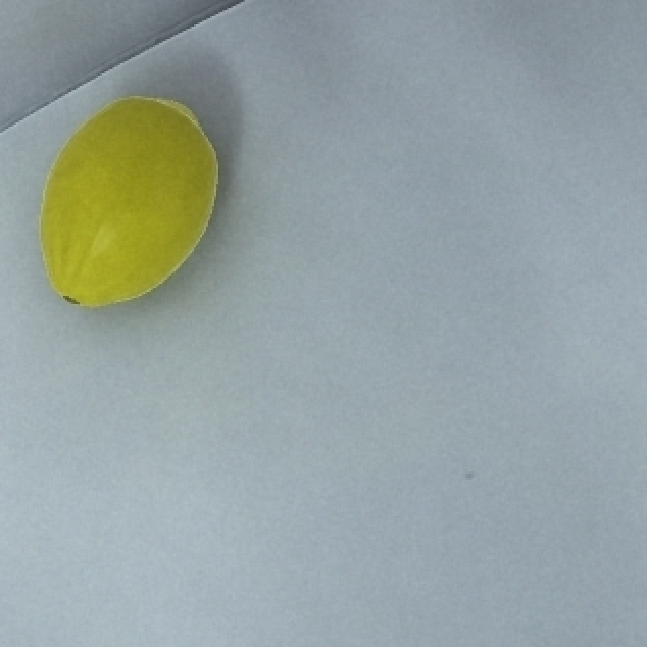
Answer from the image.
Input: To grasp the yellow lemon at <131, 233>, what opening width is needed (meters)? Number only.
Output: 0.062
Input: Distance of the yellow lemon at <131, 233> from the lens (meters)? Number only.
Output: 0.260
